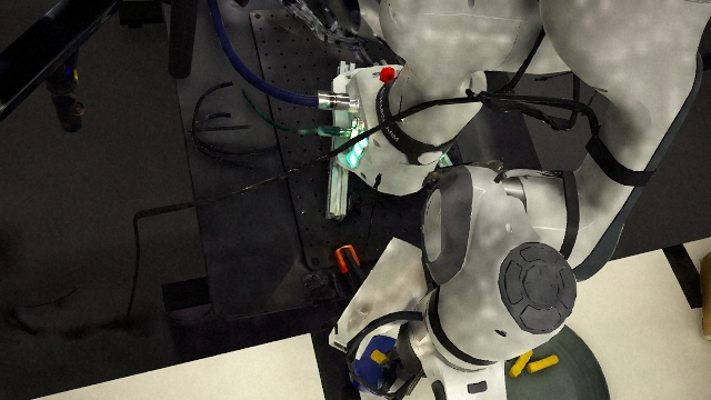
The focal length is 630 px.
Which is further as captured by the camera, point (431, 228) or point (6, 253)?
point (6, 253)

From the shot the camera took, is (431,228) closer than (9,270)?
Yes

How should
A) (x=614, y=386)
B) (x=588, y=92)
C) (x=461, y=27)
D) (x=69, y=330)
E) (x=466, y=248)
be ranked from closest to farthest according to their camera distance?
1. (x=466, y=248)
2. (x=461, y=27)
3. (x=614, y=386)
4. (x=69, y=330)
5. (x=588, y=92)

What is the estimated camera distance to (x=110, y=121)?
5.638 feet

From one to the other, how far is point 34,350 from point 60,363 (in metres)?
0.065

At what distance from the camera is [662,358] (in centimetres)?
103.7

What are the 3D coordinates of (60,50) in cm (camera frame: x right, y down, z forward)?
(-27.3, -13.8, 58.3)

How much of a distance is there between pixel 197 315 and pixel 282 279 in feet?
2.482

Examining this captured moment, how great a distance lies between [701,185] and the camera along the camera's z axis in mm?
2245

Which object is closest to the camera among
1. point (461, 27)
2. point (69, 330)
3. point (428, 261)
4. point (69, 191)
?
point (428, 261)

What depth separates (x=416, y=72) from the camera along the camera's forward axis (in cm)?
71.3

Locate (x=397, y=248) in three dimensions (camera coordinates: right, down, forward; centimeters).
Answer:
(4.4, 5.1, 66.5)

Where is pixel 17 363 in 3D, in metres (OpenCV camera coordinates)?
(-0.768, 0.372, 1.429)

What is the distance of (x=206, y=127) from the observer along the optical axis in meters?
0.963

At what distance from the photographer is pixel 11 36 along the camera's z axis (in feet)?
5.694

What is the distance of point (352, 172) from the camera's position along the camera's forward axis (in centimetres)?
99.1

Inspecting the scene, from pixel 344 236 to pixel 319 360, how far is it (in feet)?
0.611

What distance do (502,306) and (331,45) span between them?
703 mm

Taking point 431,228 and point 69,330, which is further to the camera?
point 69,330

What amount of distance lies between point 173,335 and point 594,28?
136.6cm

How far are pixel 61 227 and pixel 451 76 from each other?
1.238 metres

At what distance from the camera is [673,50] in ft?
1.348

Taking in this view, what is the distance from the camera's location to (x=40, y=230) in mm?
1557
